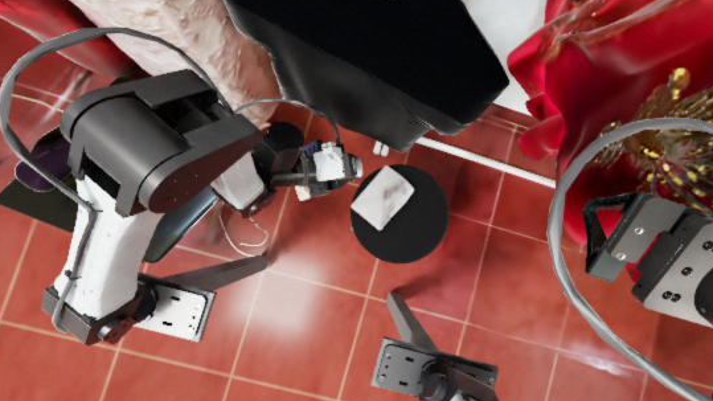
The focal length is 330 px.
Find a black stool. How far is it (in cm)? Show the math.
Pixel: (408, 245)
Endpoints: (370, 253), (436, 181)
Size in the image = sqrt((436 - 370)**2 + (253 - 181)**2) = 98 px
Physical size ~ 24.6 cm
Distance = focal length * physical size / size in the image = 330 * 24.6 / 98 = 82.8 cm
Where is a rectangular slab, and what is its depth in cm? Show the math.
Pixel: (378, 191)
Endpoints: (365, 219), (402, 176)
Size in the image = sqrt((402 - 365)**2 + (219 - 176)**2) = 57 px
Physical size ~ 13.8 cm
Distance = focal length * physical size / size in the image = 330 * 13.8 / 57 = 79.9 cm
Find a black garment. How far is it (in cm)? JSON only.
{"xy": [312, 8], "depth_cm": 41.1}
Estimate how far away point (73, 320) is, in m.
0.370
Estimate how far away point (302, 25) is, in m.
0.441
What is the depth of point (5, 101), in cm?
21.8
